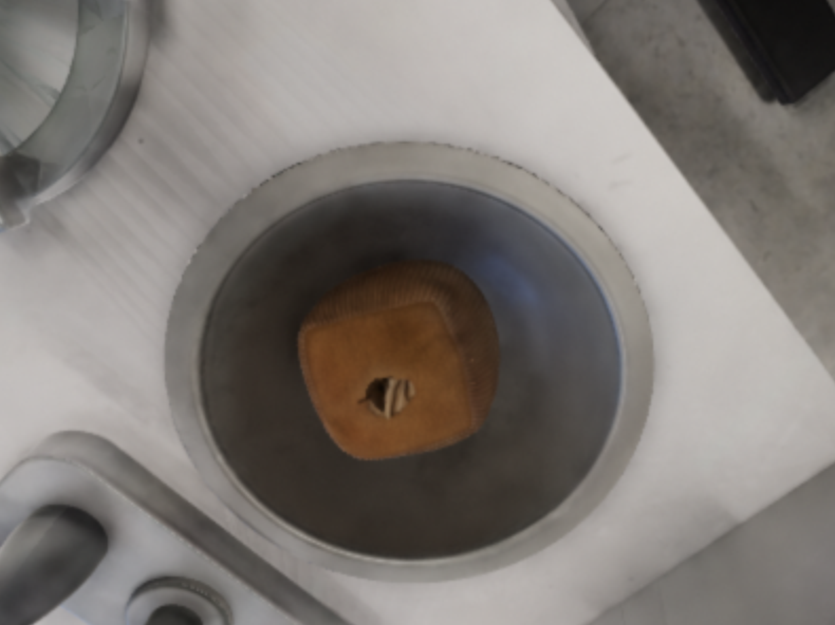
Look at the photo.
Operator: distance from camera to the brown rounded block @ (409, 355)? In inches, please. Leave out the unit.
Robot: 8.2
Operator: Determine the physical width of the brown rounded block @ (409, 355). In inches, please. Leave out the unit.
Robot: 2.9
